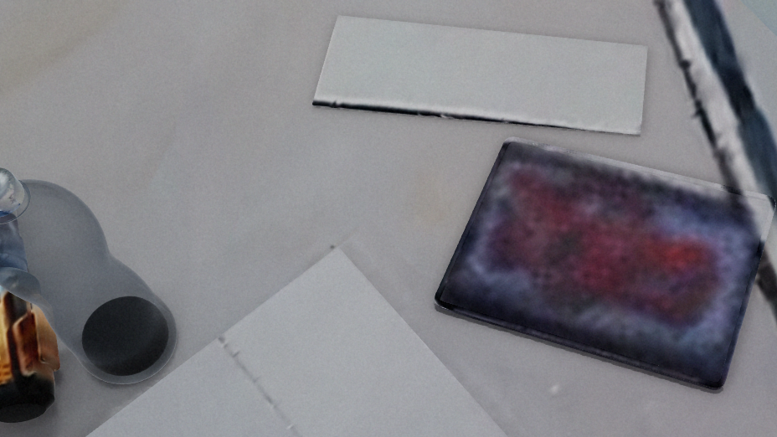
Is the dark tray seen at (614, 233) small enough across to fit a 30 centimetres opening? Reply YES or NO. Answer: YES
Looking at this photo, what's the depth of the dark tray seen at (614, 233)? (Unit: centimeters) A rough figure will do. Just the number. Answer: 85
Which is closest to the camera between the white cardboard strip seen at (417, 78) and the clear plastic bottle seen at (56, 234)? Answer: clear plastic bottle
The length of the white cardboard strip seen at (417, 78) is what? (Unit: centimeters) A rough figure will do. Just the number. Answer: 31
